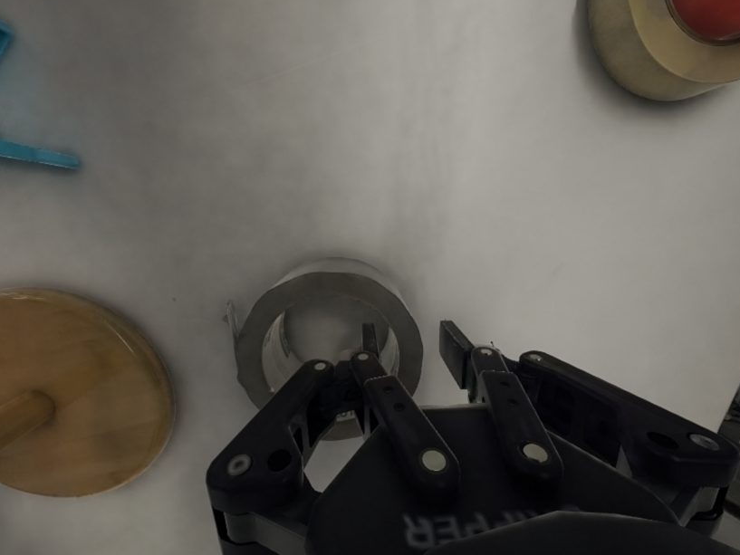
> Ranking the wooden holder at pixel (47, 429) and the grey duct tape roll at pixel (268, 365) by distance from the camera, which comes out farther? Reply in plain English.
It's the wooden holder.
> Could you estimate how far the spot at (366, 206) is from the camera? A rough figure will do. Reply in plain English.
7 inches from the camera.
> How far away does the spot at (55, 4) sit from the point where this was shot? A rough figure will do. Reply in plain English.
Its depth is about 6 inches.
